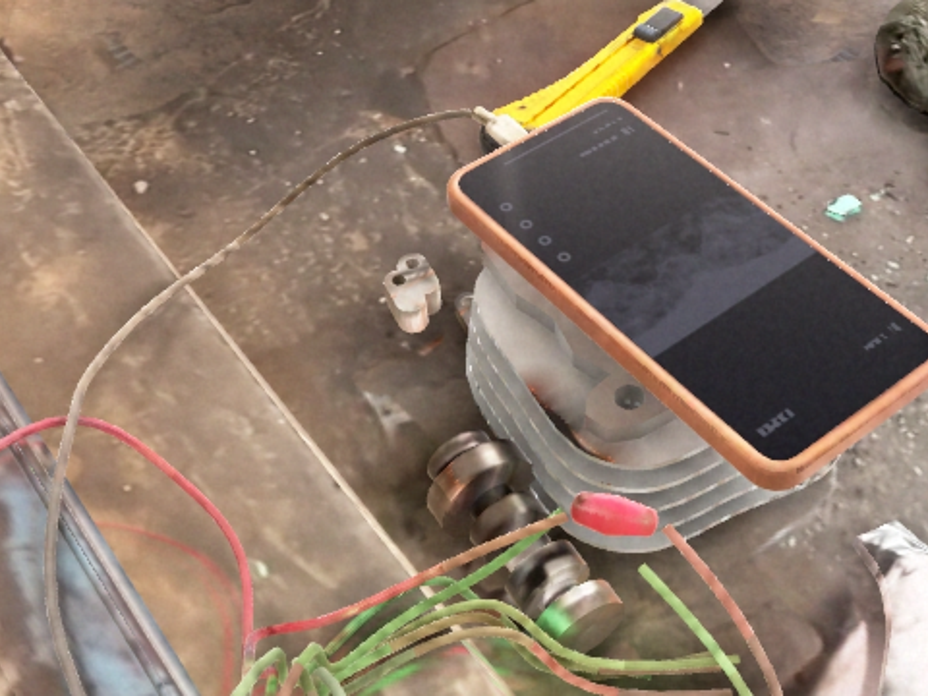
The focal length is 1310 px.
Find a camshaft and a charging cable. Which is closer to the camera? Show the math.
Camshaft: at (468, 492), depth ≈ 46.3 cm
Charging cable: at (53, 517), depth ≈ 38.2 cm
Comparison: 38.2 < 46.3
Closer to the camera: charging cable
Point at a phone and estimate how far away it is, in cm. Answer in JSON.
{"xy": [695, 244], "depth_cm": 44.2}
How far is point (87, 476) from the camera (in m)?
0.451
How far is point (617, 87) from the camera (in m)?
0.651
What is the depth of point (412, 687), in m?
0.403
